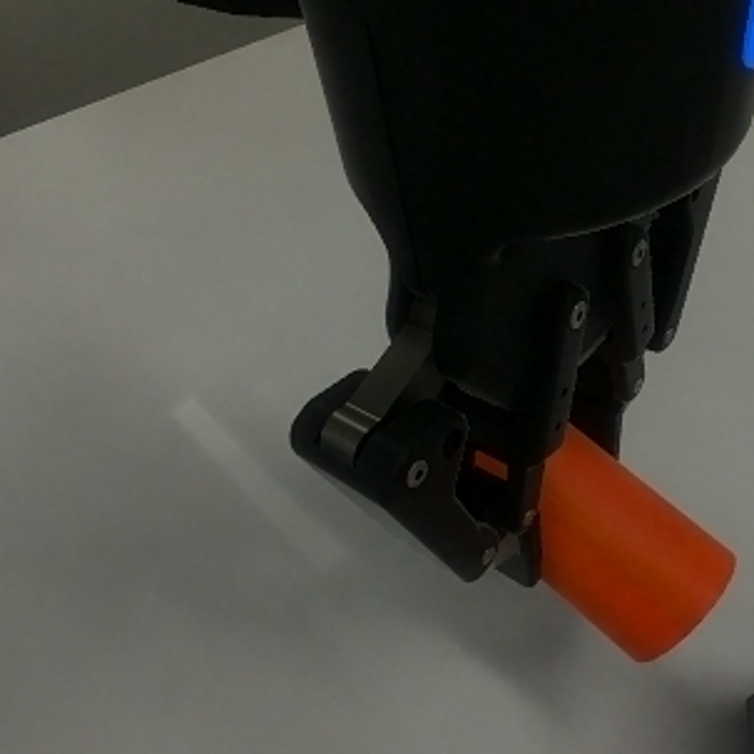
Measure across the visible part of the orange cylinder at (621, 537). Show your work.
Physical size ≈ 4.4 cm
Opposite edges: (570, 604), (658, 492)
Apparent size = sqrt((658 - 570)^2 + (604 - 492)^2) = 142 px
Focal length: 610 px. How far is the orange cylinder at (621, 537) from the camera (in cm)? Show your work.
Distance from the camera = focal length * physical size / apparent size = 610 * 4.4 / 142 = 18.9 cm
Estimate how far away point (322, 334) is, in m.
0.377
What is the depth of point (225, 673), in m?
0.248
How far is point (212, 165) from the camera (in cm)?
52.5
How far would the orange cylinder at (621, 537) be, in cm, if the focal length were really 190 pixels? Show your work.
Distance from the camera = focal length * physical size / apparent size = 190 * 4.4 / 142 = 5.9 cm
